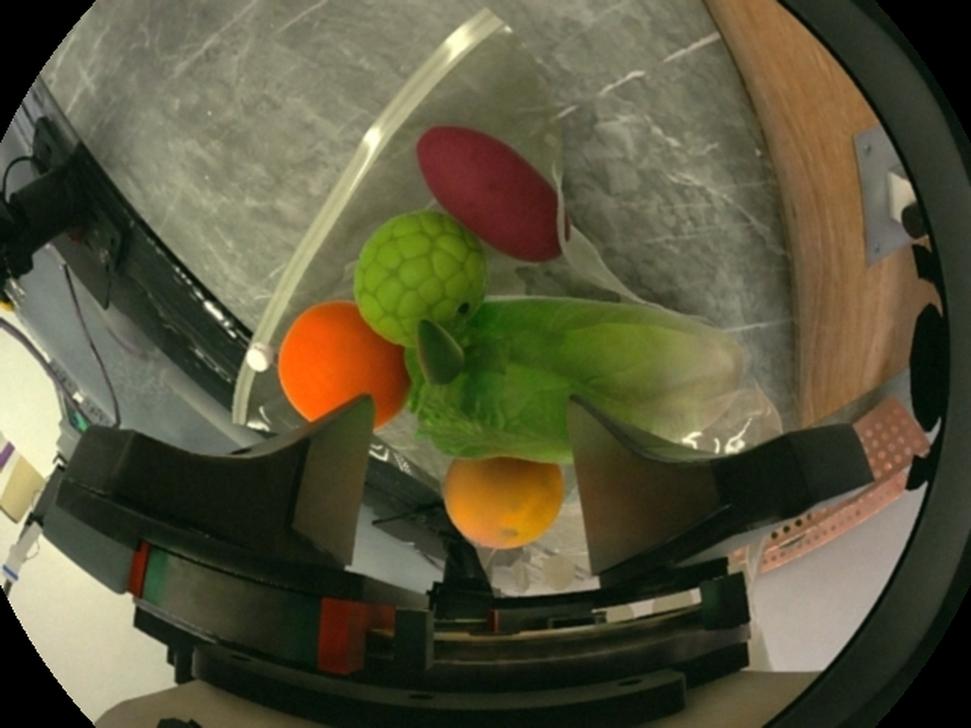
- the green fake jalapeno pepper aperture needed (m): 0.018
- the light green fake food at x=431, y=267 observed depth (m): 0.144
